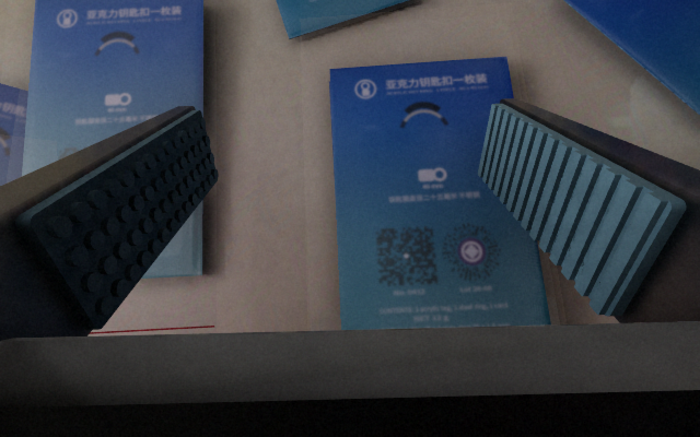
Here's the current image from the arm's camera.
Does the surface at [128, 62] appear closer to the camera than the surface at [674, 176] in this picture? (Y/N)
N.
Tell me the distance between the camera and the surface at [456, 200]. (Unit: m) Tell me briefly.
Roughly 0.134 m from the viewpoint.
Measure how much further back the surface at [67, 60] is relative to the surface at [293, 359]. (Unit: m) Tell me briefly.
0.128 m farther.
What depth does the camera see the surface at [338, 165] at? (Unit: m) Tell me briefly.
0.139 m, roughly.
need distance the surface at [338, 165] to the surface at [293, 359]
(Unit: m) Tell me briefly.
Estimated: 0.121 m.
